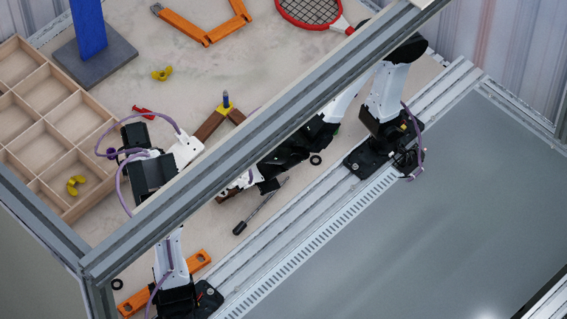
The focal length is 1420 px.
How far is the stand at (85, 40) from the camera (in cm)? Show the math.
True span ≈ 15.2 cm
Edge pixels: (57, 62), (108, 24)
Span in the image = √((108 − 57)² + (62 − 24)²) = 64 px
Distance from the camera = focal length × true span ÷ span in the image = 1420 × 15.2 ÷ 64 = 337.2 cm
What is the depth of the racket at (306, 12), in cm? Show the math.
True span ≈ 16.0 cm
Edge pixels: (276, 8), (343, 18)
Span in the image = √((343 − 276)² + (18 − 8)²) = 68 px
Distance from the camera = focal length × true span ÷ span in the image = 1420 × 16.0 ÷ 68 = 334.1 cm
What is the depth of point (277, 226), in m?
3.007
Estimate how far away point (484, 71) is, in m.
3.225
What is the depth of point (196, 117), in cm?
315.9
